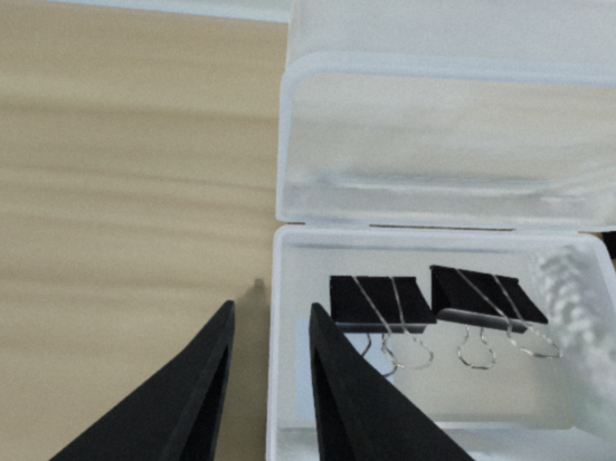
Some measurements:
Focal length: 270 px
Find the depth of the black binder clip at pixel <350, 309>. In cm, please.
Looks like 14.0 centimeters.

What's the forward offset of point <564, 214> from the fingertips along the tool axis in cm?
Still 3.8 centimeters.

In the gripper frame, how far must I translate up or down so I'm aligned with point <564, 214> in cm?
Should be 2.3 centimeters up.

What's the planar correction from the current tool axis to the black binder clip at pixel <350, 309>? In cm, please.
Go 3.9 centimeters right and 2.4 centimeters down.

